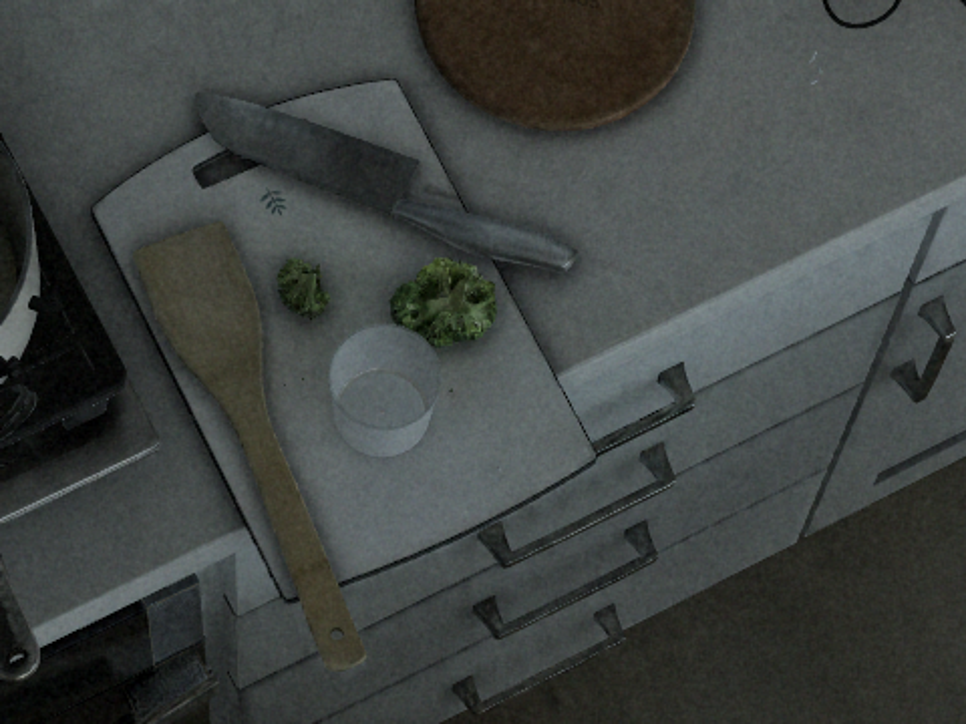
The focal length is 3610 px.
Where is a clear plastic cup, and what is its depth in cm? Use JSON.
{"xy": [395, 401], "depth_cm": 223.6}
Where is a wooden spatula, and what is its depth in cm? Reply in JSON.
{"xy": [180, 290], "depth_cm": 224.3}
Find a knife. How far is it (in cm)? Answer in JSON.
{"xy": [272, 149], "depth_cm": 228.6}
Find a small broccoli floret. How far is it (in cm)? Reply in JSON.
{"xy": [300, 284], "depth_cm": 223.3}
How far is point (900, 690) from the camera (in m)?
3.194
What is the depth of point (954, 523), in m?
3.254
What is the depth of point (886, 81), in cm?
235.8
